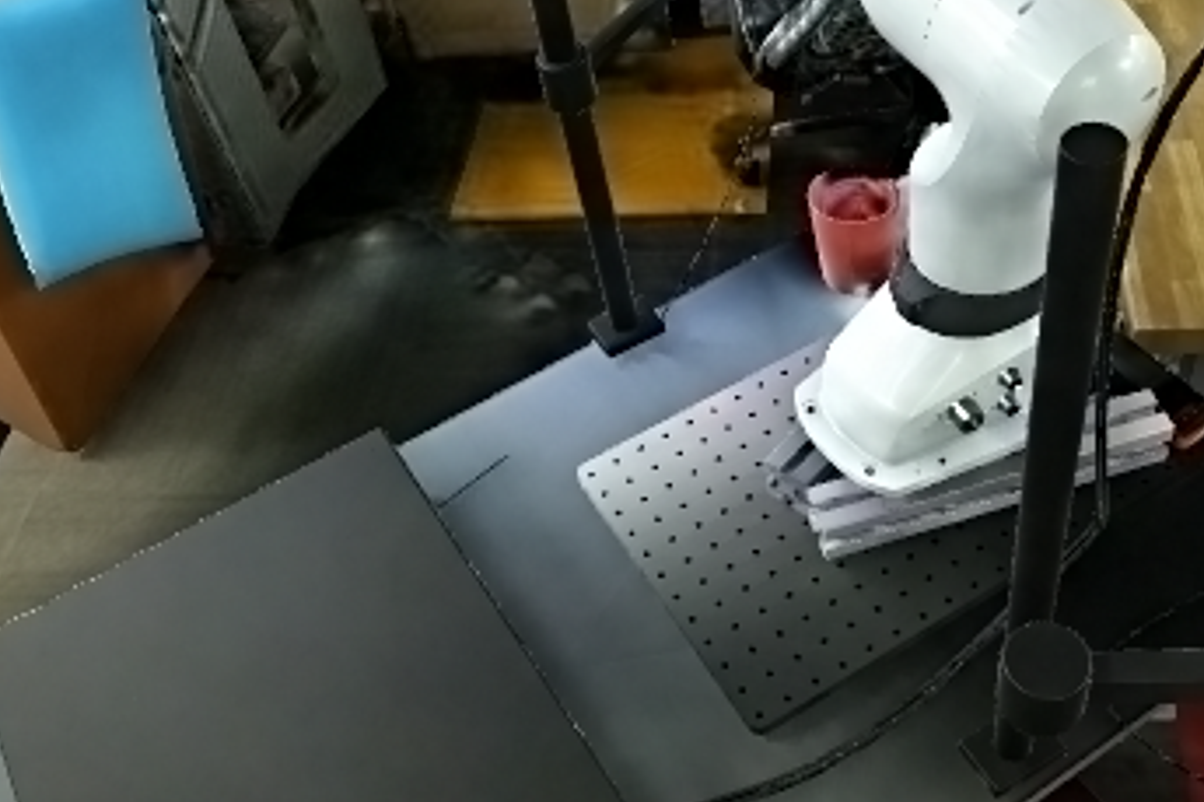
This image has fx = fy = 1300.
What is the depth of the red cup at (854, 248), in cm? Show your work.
Physical span ≈ 12.2 cm
Edges: (854, 168), (854, 296)
Span in pixels = 296 - 168 = 128 px
Depth = focal length * physical span / span in pixels = 1300 * 12.2 / 128 = 123.9 cm
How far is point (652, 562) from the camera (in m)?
1.09
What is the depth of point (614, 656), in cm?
104.7
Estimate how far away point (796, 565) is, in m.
1.07
